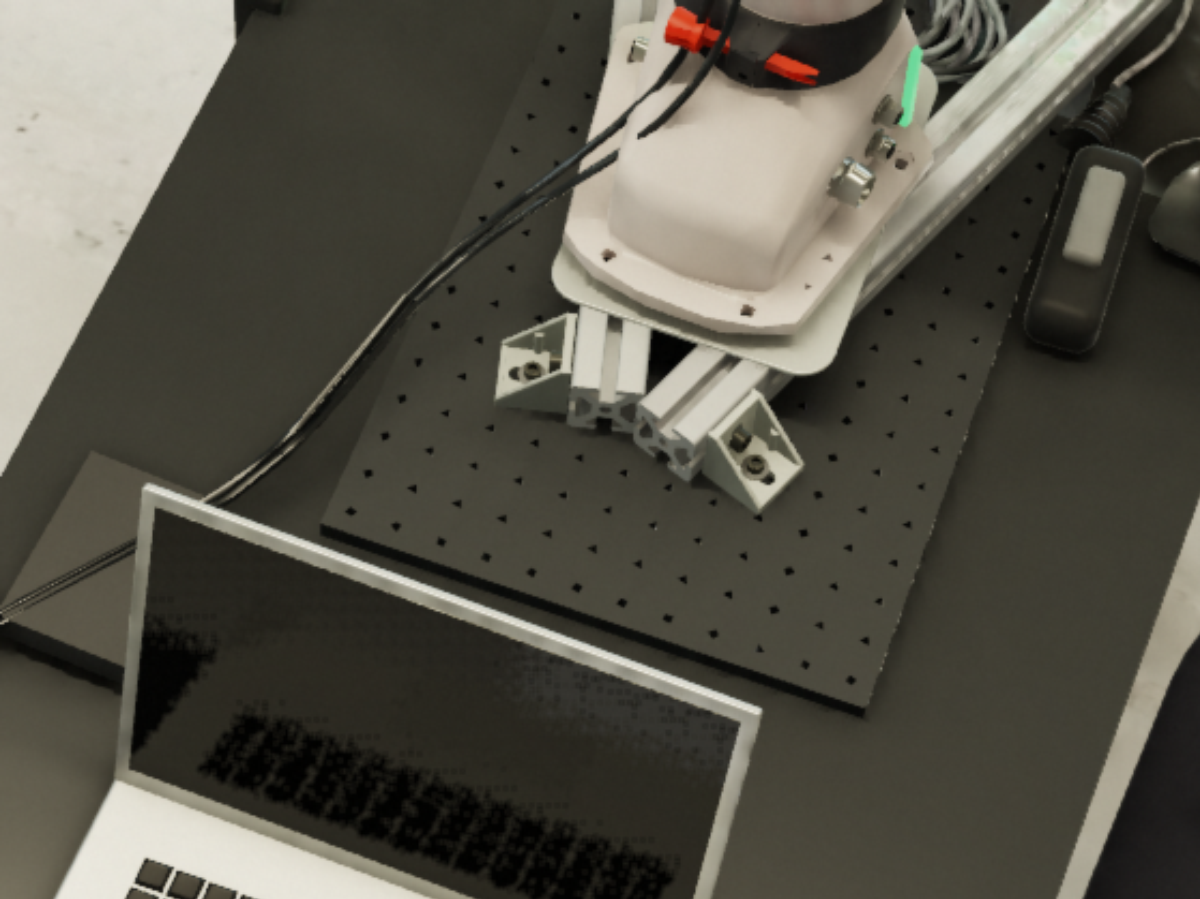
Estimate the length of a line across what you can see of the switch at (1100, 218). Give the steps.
Real size ~ 4.2 cm
Opposite edges: (1056, 210), (1131, 224)
Size in the image = sqrt((1131 - 1056)**2 + (224 - 210)**2) = 76 px
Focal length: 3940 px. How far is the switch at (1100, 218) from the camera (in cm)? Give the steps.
Depth = focal length * real size / size in the image = 3940 * 4.2 / 76 = 217.7 cm
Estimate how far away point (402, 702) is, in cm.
188.5
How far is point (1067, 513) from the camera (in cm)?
213.5
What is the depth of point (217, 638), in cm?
189.7
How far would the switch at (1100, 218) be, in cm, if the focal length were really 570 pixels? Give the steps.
Depth = focal length * real size / size in the image = 570 * 4.2 / 76 = 31.5 cm
